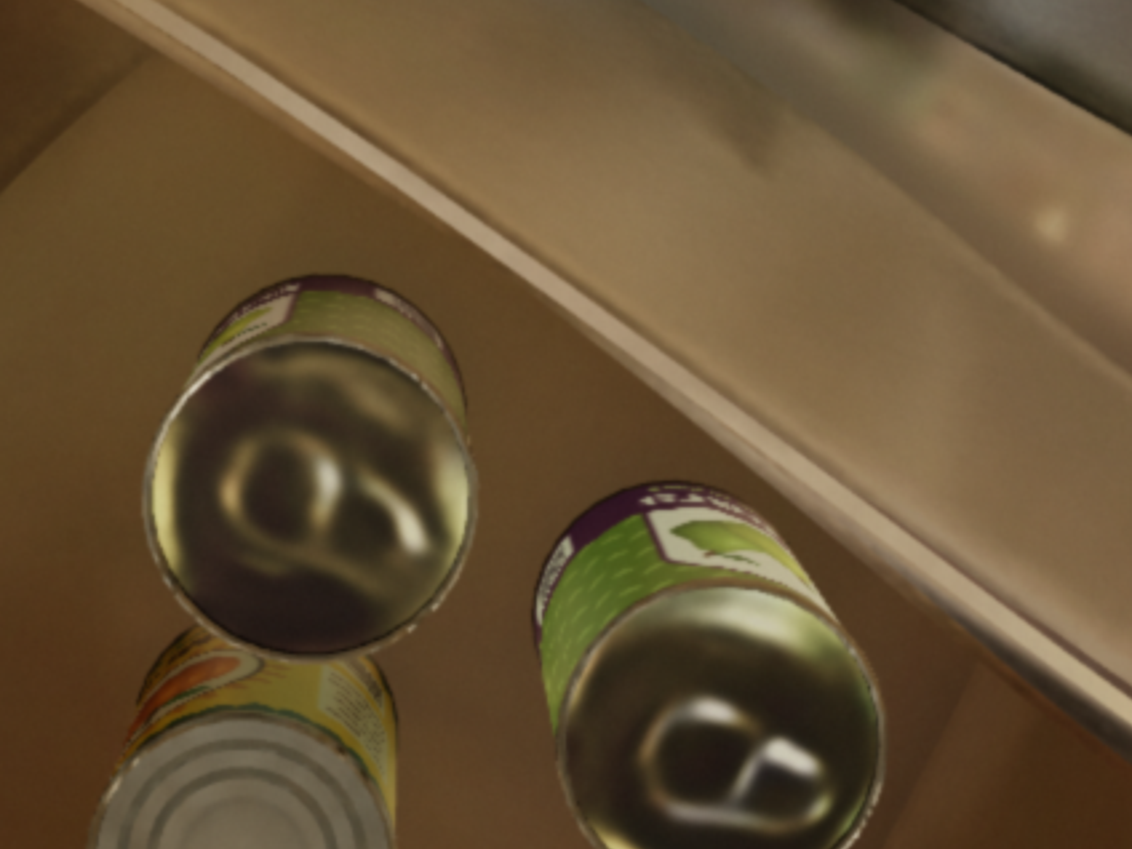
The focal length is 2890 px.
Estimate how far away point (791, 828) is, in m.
0.50
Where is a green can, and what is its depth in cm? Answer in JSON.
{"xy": [329, 385], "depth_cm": 49.0}
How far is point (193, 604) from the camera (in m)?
0.49
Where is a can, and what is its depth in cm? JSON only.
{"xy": [268, 804], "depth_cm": 50.7}
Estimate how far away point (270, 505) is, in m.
0.49
